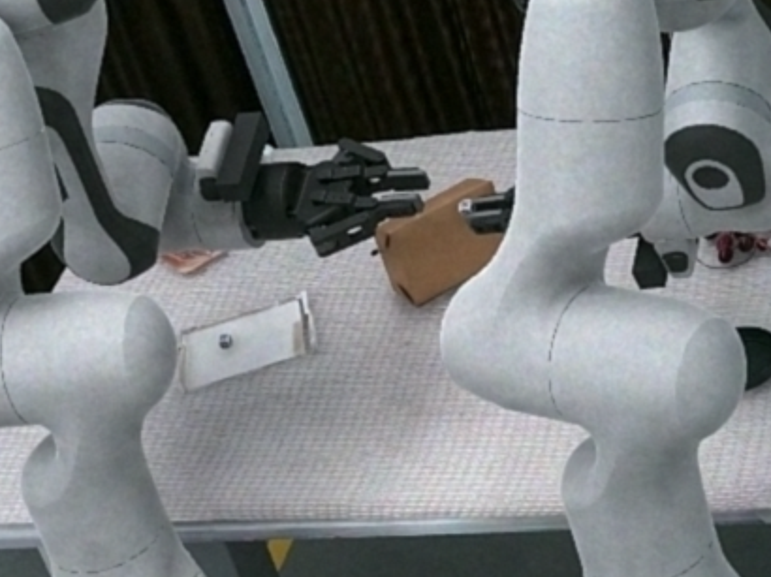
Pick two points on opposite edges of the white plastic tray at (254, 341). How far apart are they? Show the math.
Physical span ~ 14.3 cm
Edge pixels: (178, 362), (313, 320)
Apparent span = sqrt((313 - 178)**2 + (362 - 320)**2) = 141 px
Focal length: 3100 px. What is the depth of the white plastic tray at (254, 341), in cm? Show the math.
Distance from the camera = focal length * physical span / apparent span = 3100 * 14.3 / 141 = 314.4 cm
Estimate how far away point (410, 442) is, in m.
2.945
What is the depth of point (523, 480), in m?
2.849
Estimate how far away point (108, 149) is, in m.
2.896
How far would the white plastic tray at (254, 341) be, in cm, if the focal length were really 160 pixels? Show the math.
Distance from the camera = focal length * physical span / apparent span = 160 * 14.3 / 141 = 16.2 cm
